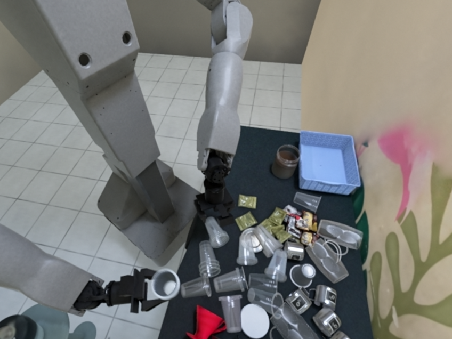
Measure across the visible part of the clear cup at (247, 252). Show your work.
True span ≈ 10.1 cm
Endpoints: (247, 234), (247, 264)
Span in the image = 264 − 234 = 30 px
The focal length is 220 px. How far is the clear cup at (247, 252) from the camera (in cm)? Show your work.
Depth = focal length × true span ÷ span in the image = 220 × 10.1 ÷ 30 = 74.1 cm
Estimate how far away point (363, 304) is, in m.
0.67
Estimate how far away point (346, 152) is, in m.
0.96
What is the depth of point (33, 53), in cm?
57.6
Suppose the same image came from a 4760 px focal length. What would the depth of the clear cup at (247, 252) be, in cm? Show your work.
Depth = focal length × true span ÷ span in the image = 4760 × 10.1 ÷ 30 = 1602.5 cm
